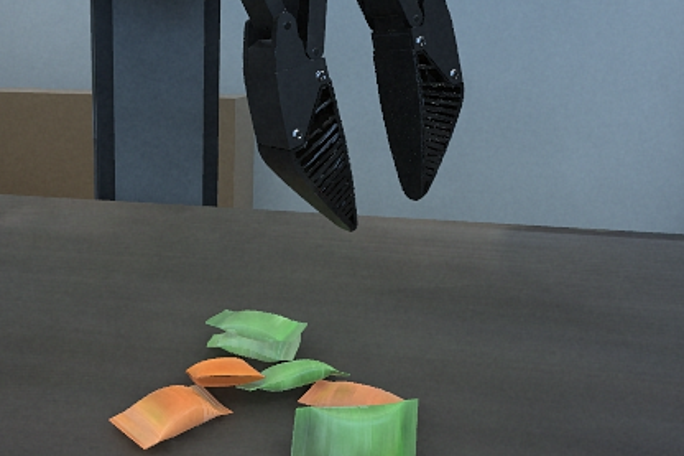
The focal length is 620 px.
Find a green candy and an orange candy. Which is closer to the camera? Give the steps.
Green candy: at (285, 330), depth ≈ 30.8 cm
Orange candy: at (142, 425), depth ≈ 24.4 cm
Compare the depths: 24.4 < 30.8
Closer: orange candy
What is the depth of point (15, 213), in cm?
61.5
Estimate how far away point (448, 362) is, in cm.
31.5
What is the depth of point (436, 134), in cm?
28.0
